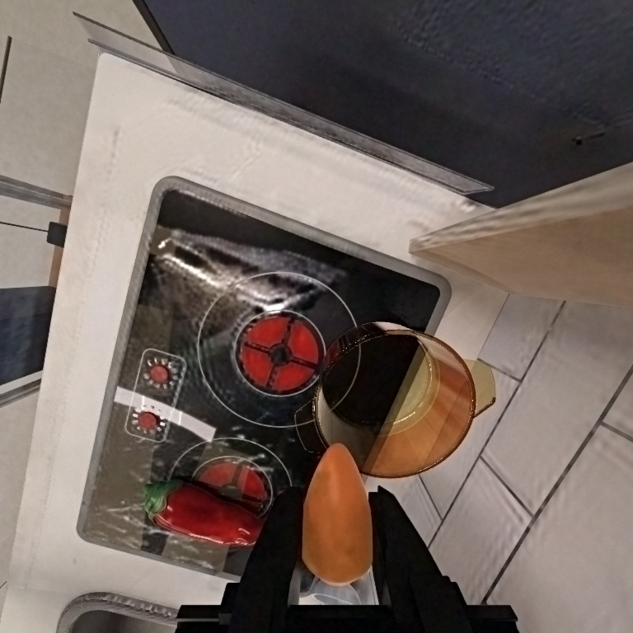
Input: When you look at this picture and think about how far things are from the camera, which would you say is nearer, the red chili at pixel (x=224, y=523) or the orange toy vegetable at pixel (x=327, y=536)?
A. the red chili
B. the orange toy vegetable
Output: B
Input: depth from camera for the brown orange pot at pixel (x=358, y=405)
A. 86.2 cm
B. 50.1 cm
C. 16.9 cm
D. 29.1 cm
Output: C
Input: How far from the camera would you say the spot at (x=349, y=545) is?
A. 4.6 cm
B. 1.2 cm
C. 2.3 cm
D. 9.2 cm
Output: D
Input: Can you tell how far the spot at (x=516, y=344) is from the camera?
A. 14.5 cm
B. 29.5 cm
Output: A
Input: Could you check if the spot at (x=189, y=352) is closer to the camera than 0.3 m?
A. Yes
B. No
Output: A
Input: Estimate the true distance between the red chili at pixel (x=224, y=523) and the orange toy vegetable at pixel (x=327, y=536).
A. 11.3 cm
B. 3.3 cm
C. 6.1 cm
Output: A
